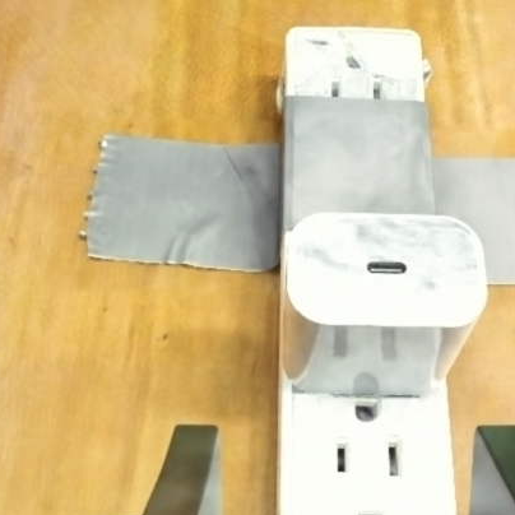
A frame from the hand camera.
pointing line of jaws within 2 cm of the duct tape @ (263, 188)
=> No.
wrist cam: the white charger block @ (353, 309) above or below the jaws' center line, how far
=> 2.0 cm up.
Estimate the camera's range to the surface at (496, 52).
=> About 29.5 cm.
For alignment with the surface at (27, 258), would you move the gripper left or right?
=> Left.
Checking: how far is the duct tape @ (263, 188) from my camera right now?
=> About 26.0 cm.
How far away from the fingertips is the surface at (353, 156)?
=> About 12.0 cm.
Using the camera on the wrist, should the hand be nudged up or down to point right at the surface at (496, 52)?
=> Up.
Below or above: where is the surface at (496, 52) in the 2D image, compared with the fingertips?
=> Above.
